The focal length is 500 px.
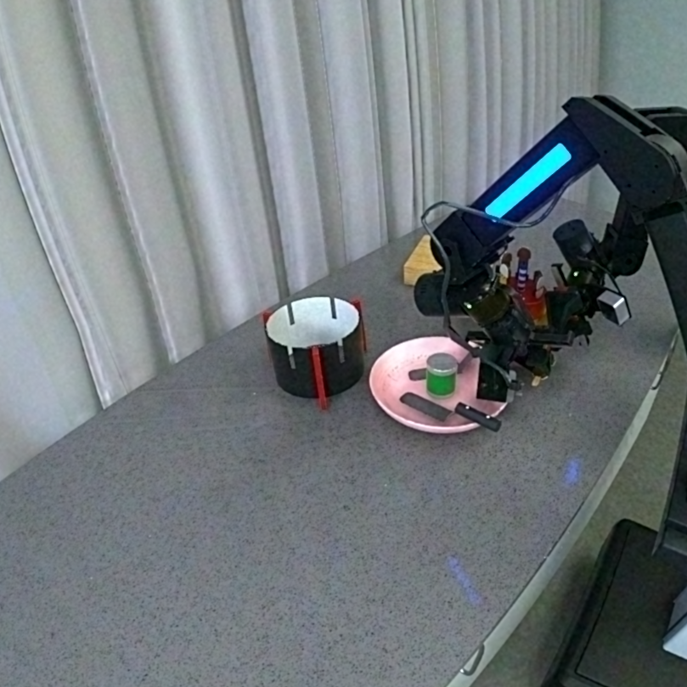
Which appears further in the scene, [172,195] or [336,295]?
[336,295]

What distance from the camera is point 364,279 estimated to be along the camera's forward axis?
1.14m

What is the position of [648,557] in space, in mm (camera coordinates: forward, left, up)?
(1027, -788, -511)

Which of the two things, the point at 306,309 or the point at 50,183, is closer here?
the point at 50,183

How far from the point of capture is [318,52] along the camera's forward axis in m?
0.96

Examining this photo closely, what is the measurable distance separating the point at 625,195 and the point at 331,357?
49.3 centimetres

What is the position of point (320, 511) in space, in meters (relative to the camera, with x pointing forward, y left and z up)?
(0.628, 0.030, -0.219)

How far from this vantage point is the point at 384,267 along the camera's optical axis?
46.70 inches

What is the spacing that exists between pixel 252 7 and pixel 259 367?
70.6 cm

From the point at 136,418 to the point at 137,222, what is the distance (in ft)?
1.14

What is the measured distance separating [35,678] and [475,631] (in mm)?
540

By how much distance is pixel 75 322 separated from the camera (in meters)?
0.81

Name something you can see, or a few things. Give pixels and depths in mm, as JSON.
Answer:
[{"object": "tin", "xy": [444, 381], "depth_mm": 753}, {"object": "black cylinder", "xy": [312, 370], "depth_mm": 770}]

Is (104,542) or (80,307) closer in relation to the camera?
(104,542)

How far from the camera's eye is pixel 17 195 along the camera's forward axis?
63.1 cm

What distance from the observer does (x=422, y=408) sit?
2.490 ft

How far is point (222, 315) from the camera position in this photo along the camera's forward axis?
1.06m

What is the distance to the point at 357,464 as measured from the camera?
0.69m
